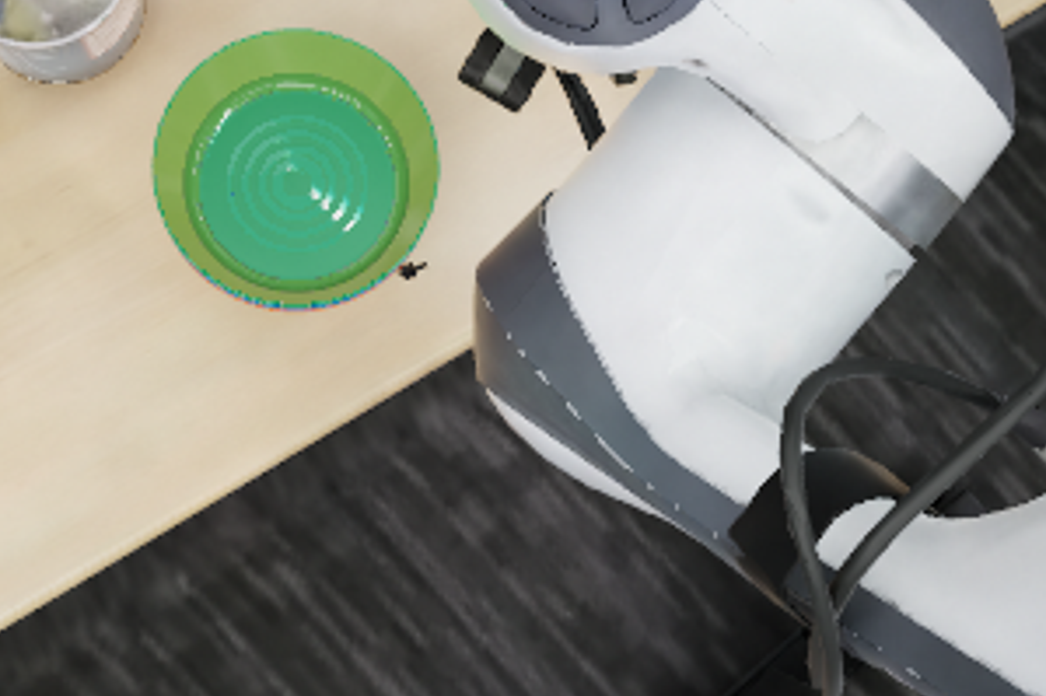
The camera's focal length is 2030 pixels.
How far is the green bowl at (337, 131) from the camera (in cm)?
86.7
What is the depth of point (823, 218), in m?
0.554
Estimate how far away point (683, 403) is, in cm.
53.9
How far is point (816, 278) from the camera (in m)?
0.559
